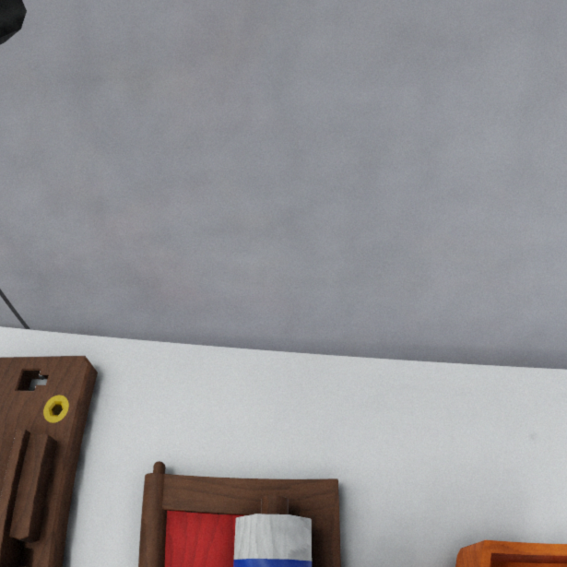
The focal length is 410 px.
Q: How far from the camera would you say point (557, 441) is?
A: Maybe 141 millimeters.
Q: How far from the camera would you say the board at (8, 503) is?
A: Maybe 114 millimeters.
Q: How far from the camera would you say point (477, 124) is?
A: Maybe 100 millimeters.
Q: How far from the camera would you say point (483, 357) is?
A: Maybe 180 millimeters.
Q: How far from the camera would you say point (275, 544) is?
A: Maybe 100 millimeters.
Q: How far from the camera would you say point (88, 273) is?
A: Maybe 163 millimeters.
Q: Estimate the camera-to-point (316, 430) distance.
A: Estimated at 156 millimeters.
